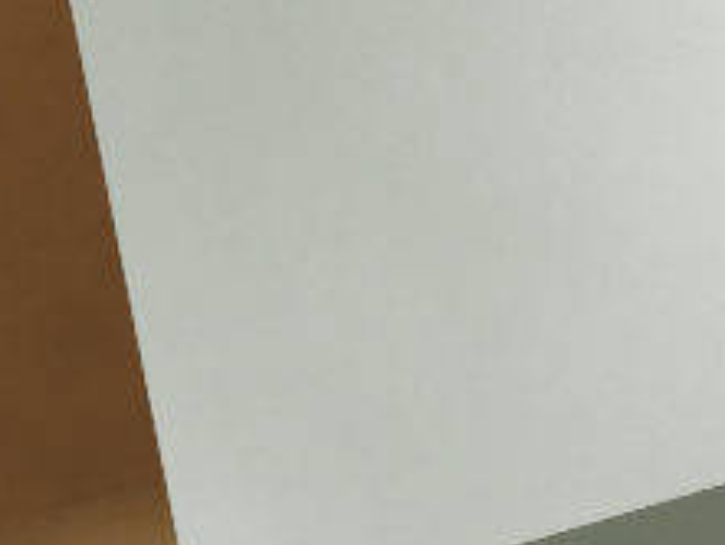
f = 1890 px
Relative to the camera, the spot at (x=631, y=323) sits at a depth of 1.39m.
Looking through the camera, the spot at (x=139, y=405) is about 2.05m away.
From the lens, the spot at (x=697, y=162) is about 1.45m away.
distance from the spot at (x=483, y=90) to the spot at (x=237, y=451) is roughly 0.36m
